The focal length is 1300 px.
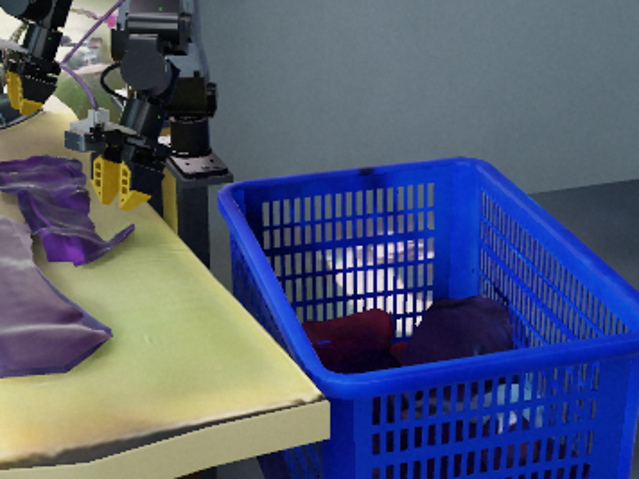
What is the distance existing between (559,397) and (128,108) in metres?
0.660

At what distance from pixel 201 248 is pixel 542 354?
79.6 centimetres

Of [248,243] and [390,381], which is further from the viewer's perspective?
[248,243]

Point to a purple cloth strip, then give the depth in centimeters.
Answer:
[61,237], 172.7 centimeters

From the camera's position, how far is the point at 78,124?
1.649 m

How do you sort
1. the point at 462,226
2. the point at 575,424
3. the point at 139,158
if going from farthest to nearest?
the point at 462,226 → the point at 139,158 → the point at 575,424

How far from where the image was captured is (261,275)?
166.4 cm

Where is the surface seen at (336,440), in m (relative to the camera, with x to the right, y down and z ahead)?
(0.019, 0.225, 1.467)

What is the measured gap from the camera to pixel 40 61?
2017 mm

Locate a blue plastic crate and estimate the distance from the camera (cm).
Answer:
[458, 180], 204.9 cm

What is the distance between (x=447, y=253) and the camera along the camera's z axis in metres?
2.100

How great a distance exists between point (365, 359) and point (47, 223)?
50.1cm

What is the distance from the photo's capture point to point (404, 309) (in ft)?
6.970

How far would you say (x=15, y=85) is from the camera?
2.081 meters

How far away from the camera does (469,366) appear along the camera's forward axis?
143.7cm

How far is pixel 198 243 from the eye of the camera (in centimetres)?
210.6

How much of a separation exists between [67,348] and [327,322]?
0.680 meters

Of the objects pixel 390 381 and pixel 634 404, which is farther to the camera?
pixel 634 404

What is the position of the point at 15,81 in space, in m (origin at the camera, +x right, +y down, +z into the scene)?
(-0.490, -0.254, 2.079)
